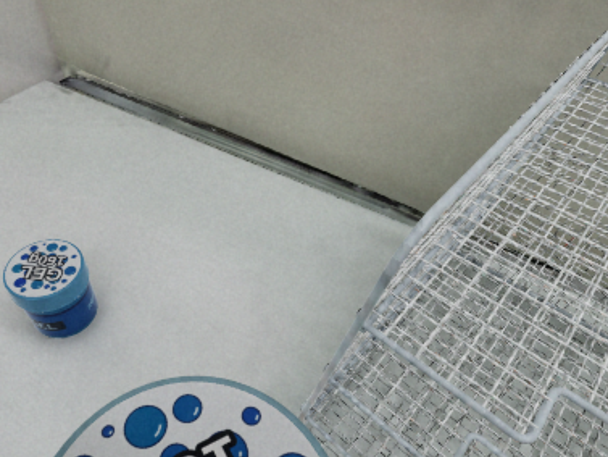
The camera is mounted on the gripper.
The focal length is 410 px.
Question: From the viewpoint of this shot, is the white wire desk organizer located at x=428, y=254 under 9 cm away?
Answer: no

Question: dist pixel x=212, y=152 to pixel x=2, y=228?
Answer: around 28.7 cm

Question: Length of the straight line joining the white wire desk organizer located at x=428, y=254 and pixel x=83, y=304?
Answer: around 28.9 cm

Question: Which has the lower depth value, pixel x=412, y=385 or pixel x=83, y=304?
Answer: pixel x=83, y=304

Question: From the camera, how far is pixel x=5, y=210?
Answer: around 42.7 cm

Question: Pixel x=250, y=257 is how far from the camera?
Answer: around 44.6 cm

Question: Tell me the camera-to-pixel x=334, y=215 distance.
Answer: around 51.8 cm

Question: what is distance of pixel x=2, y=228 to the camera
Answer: around 40.8 cm

